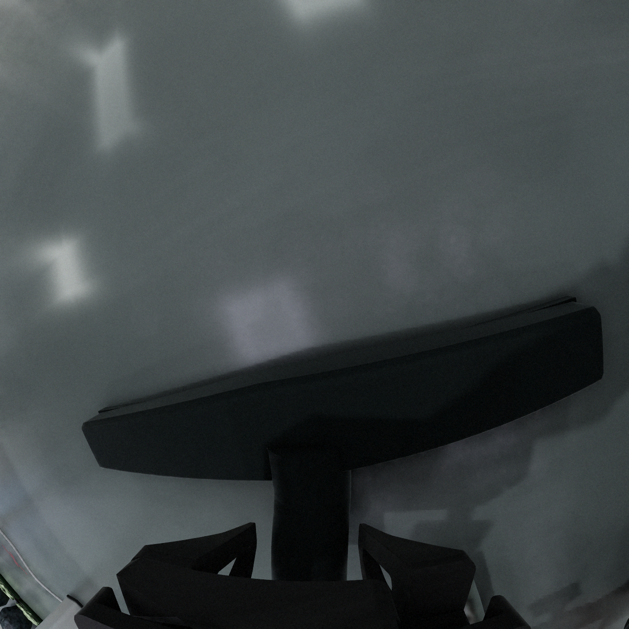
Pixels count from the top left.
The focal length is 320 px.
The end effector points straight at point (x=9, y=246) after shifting 27.0 cm to the left and 17.5 cm up.
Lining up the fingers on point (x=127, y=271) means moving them 10.2 cm to the left and 13.5 cm up.
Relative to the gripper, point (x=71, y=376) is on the left.
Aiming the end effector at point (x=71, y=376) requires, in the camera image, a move up.
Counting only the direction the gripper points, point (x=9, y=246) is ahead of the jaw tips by 3.5 cm.
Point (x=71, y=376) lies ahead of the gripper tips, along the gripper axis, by 4.4 cm.
